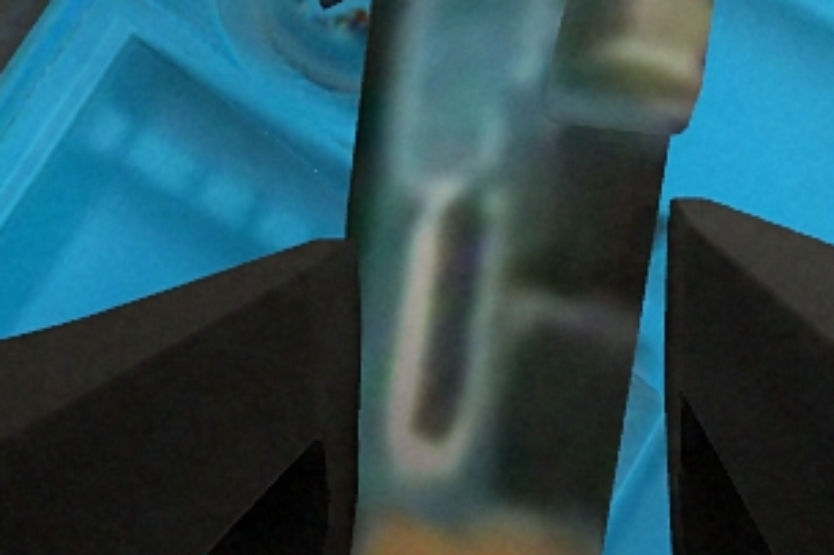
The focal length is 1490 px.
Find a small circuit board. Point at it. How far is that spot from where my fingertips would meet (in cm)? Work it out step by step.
Where the fingertips would meet: at (512, 308), depth ≈ 9.9 cm
Small circuit board: at (548, 241), depth ≈ 9.9 cm
Forward = object depth − fingertip depth = 9.9 − 9.9 = 0.0 cm
Right of the fingertips ≈ 0.2 cm
Down from the fingertips ≈ -0.4 cm
Straight-line distance = √(forward² + right² + down²) = √(0.0² + 0.2² + (-0.4)²) = 0.4 cm
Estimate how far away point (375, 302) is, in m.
0.099
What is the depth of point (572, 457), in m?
0.097
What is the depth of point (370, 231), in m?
0.100
